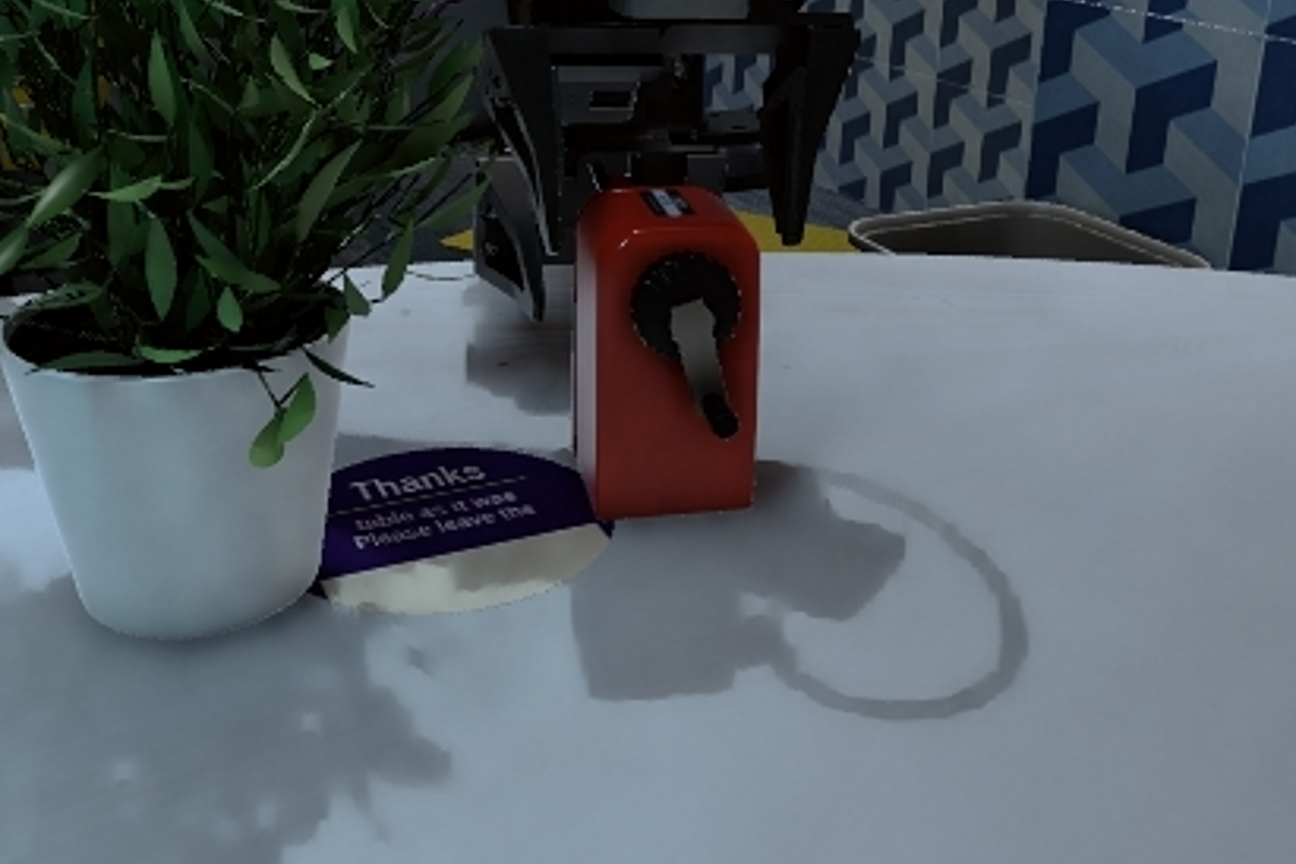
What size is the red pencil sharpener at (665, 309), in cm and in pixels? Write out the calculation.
Actual size ≈ 12.7 cm
Endpoints: (665, 186), (665, 517)
Size in the image = 517 - 186 = 331 px
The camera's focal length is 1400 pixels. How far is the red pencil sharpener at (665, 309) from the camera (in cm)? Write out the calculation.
Depth = focal length × actual size / size in the image = 1400 × 12.7 / 331 = 53.7 cm
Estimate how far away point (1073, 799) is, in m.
0.39
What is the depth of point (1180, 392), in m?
0.67
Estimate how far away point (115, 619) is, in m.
0.44
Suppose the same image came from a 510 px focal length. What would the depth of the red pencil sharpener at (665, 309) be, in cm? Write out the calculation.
Depth = focal length × actual size / size in the image = 510 × 12.7 / 331 = 19.6 cm
